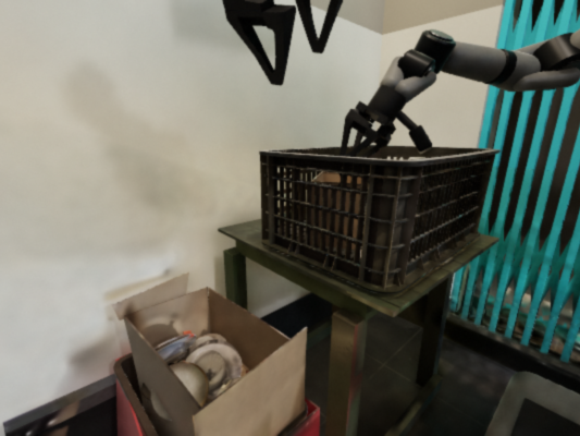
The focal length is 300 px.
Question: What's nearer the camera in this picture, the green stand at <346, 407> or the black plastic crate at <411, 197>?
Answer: black plastic crate

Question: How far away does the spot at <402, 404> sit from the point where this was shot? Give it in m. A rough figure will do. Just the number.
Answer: 0.88

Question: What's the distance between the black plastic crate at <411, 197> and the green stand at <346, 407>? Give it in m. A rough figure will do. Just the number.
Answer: 0.38

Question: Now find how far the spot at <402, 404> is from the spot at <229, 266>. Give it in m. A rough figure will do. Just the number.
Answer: 0.65

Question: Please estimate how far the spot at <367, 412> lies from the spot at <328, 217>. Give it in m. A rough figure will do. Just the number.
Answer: 0.64

